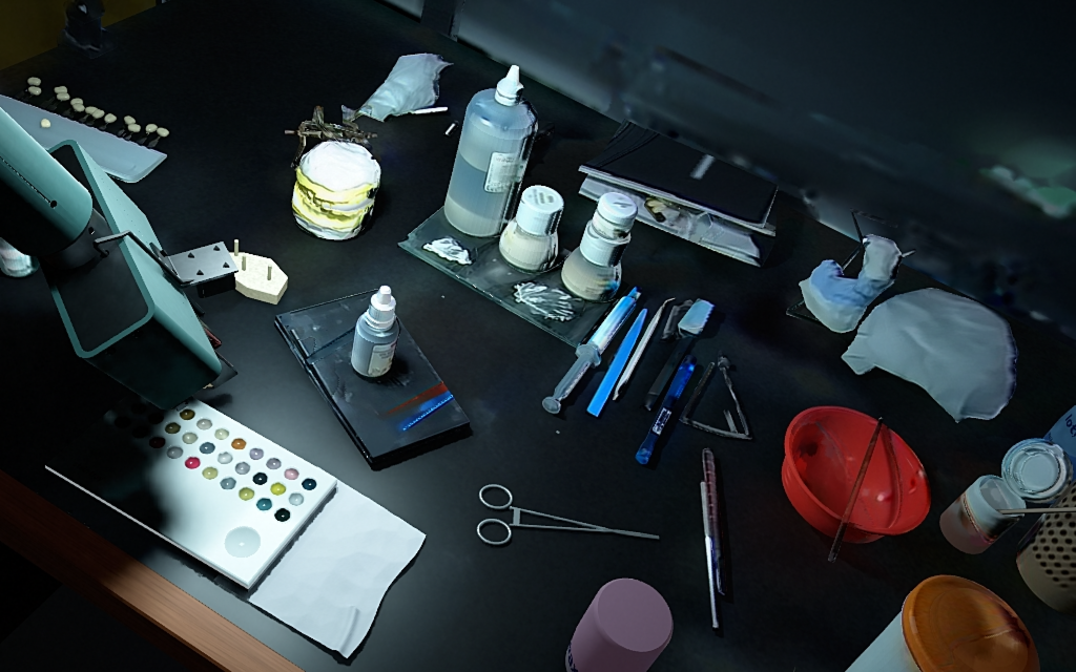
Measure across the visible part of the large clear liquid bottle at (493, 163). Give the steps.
Actual span ≈ 5.8 cm
Edges: (457, 153), (524, 172)
Apparent span = √((524 - 457)² + (172 - 153)²) = 70 px
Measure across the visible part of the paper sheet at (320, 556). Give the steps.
Actual span ≈ 9.8 cm
Edges: (281, 620), (360, 493)
Apparent span = √((360 - 281)² + (620 - 493)²) = 150 px
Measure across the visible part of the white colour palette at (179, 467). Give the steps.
Actual span ≈ 15.2 cm
Edges: (98, 419), (294, 536)
Apparent span = √((294 - 98)² + (536 - 419)²) = 228 px
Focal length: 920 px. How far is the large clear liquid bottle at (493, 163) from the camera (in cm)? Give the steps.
Depth = focal length × actual span / apparent span = 920 × 5.8 / 70 = 76.2 cm
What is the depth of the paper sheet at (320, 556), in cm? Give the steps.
Depth = focal length × actual span / apparent span = 920 × 9.8 / 150 = 60.1 cm
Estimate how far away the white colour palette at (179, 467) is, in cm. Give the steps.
Depth = focal length × actual span / apparent span = 920 × 15.2 / 228 = 61.3 cm
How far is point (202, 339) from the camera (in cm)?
52.8
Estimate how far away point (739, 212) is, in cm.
88.3
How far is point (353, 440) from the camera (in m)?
0.641
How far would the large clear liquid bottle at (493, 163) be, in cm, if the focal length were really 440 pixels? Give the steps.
Depth = focal length × actual span / apparent span = 440 × 5.8 / 70 = 36.5 cm
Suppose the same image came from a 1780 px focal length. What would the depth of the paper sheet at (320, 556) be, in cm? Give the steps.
Depth = focal length × actual span / apparent span = 1780 × 9.8 / 150 = 116.3 cm
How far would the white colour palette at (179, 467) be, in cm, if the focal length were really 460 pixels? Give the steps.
Depth = focal length × actual span / apparent span = 460 × 15.2 / 228 = 30.7 cm
